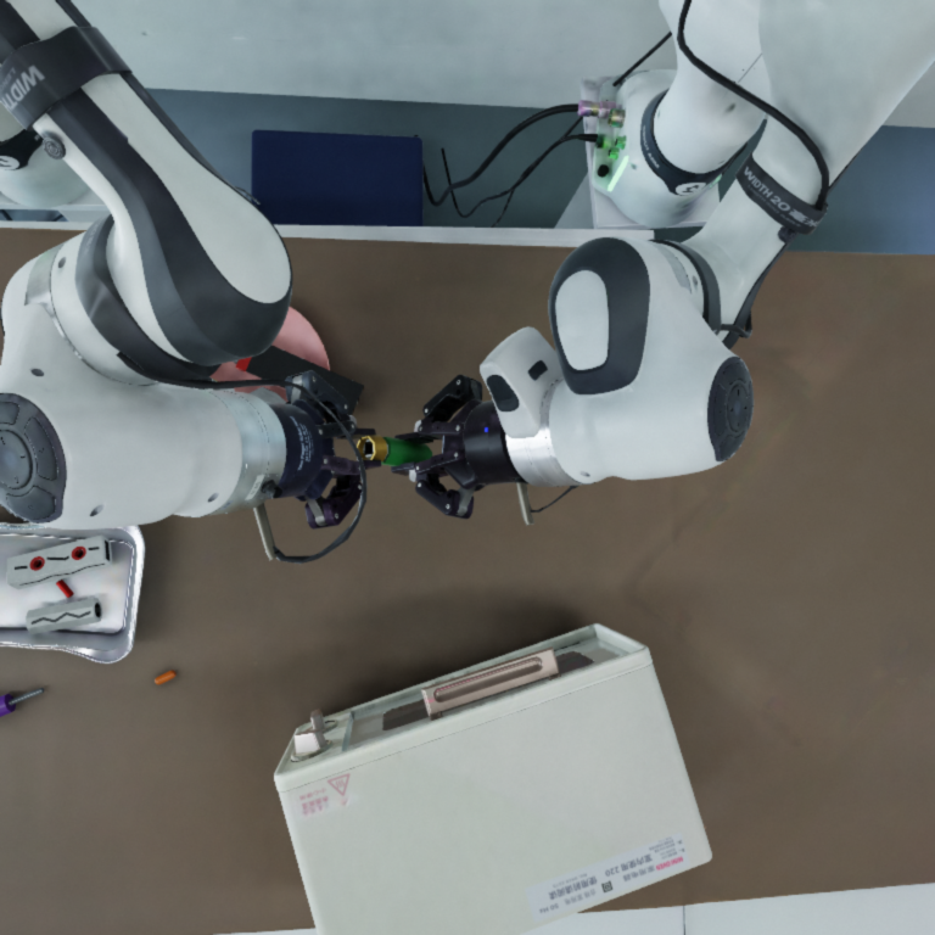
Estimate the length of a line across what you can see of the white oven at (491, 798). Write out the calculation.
Physical span ≈ 35.8 cm
Opposite edges: (297, 859), (677, 741)
Span in the image = √((677 − 297)² + (859 − 741)²) = 398 px
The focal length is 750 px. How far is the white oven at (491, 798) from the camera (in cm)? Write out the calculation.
Distance from the camera = focal length × physical span ÷ span in the image = 750 × 35.8 ÷ 398 = 67.5 cm
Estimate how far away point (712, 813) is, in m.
0.90
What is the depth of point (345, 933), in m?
0.65
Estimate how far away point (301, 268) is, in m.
0.89
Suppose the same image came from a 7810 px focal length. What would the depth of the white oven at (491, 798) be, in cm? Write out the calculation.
Distance from the camera = focal length × physical span ÷ span in the image = 7810 × 35.8 ÷ 398 = 702.5 cm
